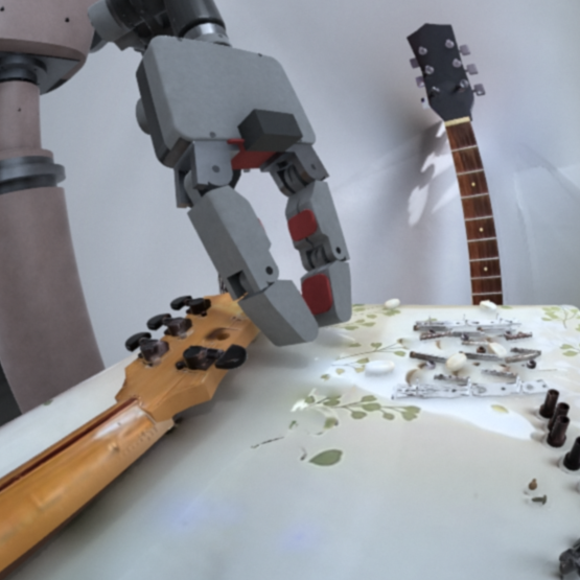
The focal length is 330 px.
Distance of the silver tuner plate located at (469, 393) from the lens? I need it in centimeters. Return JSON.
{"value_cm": 17.6}
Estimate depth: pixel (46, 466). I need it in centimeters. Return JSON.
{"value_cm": 11.3}
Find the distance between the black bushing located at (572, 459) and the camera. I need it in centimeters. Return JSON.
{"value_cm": 10.3}
